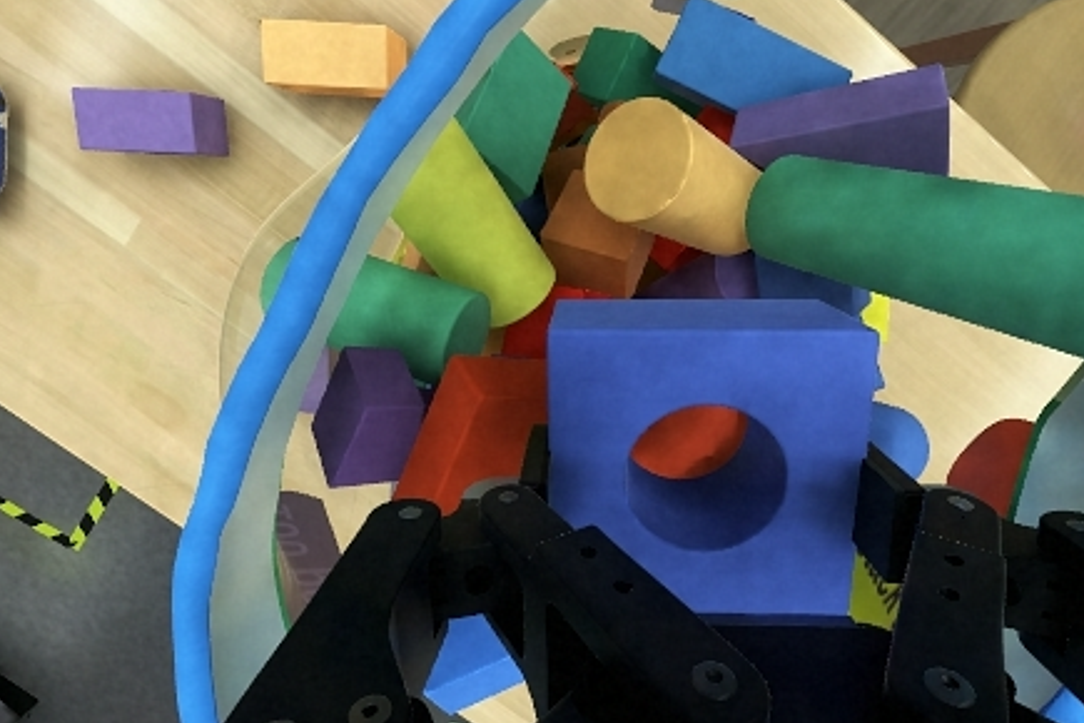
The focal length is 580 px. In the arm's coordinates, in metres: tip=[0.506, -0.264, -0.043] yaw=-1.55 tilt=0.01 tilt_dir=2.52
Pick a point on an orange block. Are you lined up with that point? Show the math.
Orange block: pixel (302, 66)
Going straight down, the gripper lands at: (663, 384)
Error right in the picture ≈ -0.198 m
Error up in the picture ≈ 0.141 m
Picture right, in the arm's axes = (cos(yaw), sin(yaw)) = (cos(-1.55), sin(-1.55)) = (0.021, -1.000)
Picture up, in the arm's axes = (-sin(yaw), cos(yaw)) = (1.000, 0.021)
Move = error right · picture right + error up · picture up = -0.198 · (0.021, -1.000) + 0.141 · (1.000, 0.021) = (0.137, 0.201) m
New position = tip + move = (0.506, -0.264) + (0.137, 0.201) = (0.643, -0.063) m
Distance to move = √(0.137² + 0.201²) = 0.243 m
Lined up (within 0.02 m)? 0.243 ≥ 0.02, so no
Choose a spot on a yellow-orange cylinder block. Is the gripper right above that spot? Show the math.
Yellow-orange cylinder block: pixel (664, 178)
Going straight down, the gripper lands at: (663, 384)
Error right in the picture ≈ -0.005 m
Error up in the picture ≈ 0.074 m
Picture right, in the arm's axes = (cos(yaw), sin(yaw)) = (cos(-1.55), sin(-1.55)) = (0.021, -1.000)
Picture up, in the arm's axes = (-sin(yaw), cos(yaw)) = (1.000, 0.021)
Move = error right · picture right + error up · picture up = -0.005 · (0.021, -1.000) + 0.074 · (1.000, 0.021) = (0.074, 0.007) m
New position = tip + move = (0.506, -0.264) + (0.074, 0.007) = (0.580, -0.257) m
Distance to move = √(0.074² + 0.007²) = 0.074 m
Lined up (within 0.02 m)? 0.074 ≥ 0.02, so no
